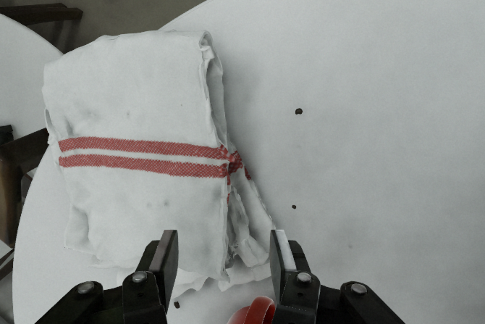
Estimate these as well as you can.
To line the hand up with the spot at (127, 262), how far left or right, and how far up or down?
8.5 centimeters left and 7.5 centimeters down, then it's aligned.
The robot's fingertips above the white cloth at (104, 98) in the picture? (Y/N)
N.
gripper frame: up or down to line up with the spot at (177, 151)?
In the end effector's frame, the vertical direction toward the spot at (177, 151) is up.
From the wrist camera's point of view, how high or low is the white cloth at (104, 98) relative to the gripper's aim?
Roughly 6.6 centimeters up.
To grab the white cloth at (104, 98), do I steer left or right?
left
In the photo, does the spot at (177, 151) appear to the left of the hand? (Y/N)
Y
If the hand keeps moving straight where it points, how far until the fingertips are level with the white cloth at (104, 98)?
8.9 centimeters forward.
